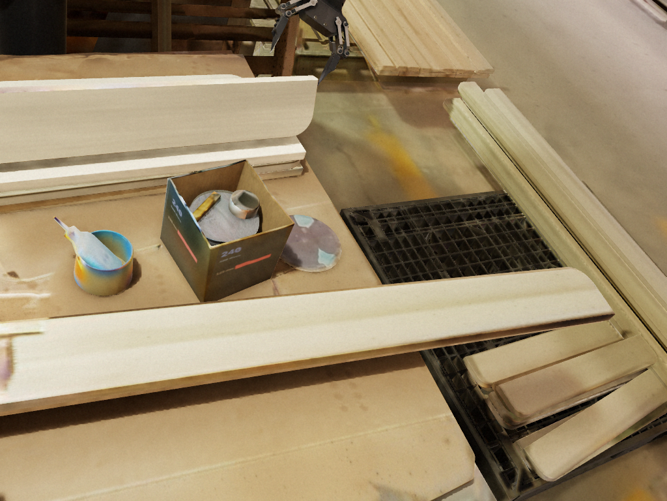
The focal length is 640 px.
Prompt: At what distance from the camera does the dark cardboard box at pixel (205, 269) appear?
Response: About 33.5 inches.

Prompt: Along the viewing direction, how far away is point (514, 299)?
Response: Its depth is about 39.3 inches.

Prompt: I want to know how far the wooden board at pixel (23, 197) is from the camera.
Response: 34.8 inches from the camera.

